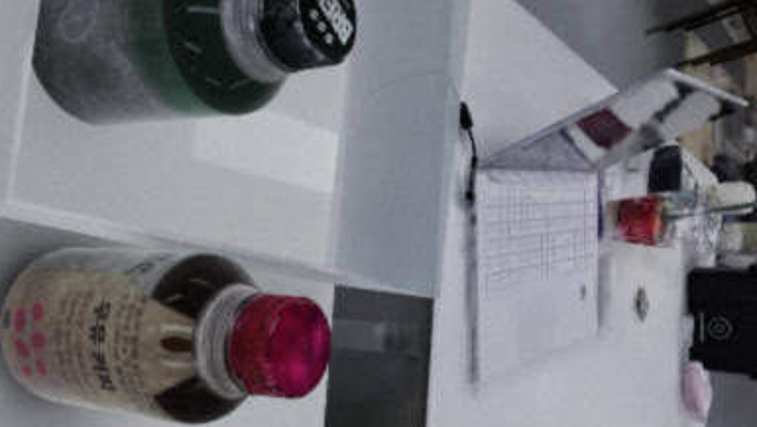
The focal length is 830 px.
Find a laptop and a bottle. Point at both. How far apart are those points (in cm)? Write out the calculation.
Laptop: at (553, 183), depth ≈ 105.6 cm
Bottle: at (97, 343), depth ≈ 30.1 cm
Difference in the image plane ≈ 30.8 cm
Depth difference = 105.6 - 30.1 = 75.5 cm
Distance = √(difference in the image plane² + depth difference²) = √(30.8² + 75.5²) = 81.5 cm
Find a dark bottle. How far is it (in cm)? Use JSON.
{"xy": [144, 44], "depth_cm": 30.0}
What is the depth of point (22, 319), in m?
0.324
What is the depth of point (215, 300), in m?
0.299
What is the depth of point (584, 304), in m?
1.163
